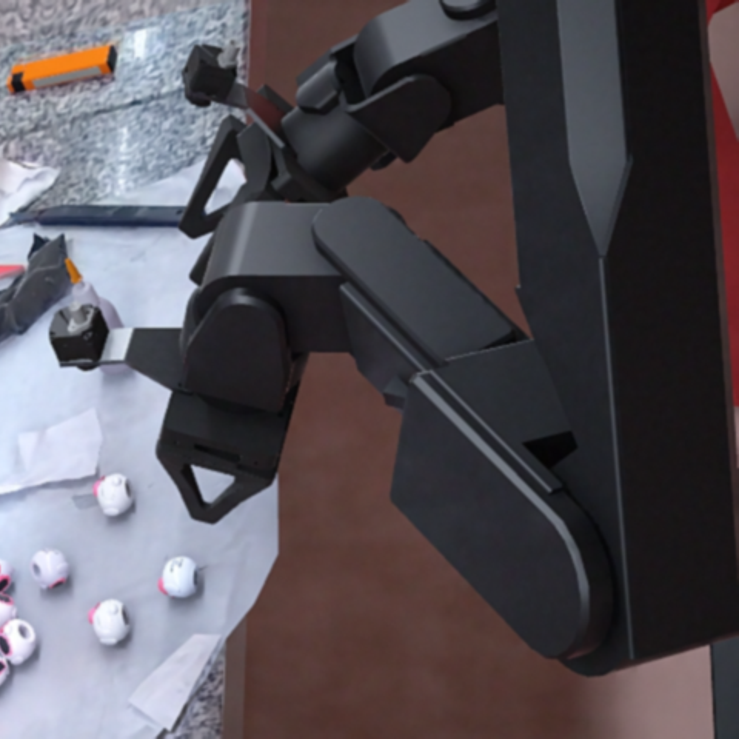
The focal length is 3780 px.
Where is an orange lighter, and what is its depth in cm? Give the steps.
Pixel: (99, 57)
Edges: (7, 81), (116, 57)
Size in the image = √((116 - 7)² + (81 - 57)²) = 112 px
True size ≈ 8.1 cm
Distance from the camera = focal length · true size / size in the image = 3780 · 8.1 / 112 = 273.4 cm
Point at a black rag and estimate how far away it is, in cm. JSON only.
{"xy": [2, 319], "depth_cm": 246.3}
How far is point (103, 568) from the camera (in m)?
2.27
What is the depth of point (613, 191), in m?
1.74
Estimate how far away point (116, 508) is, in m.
2.29
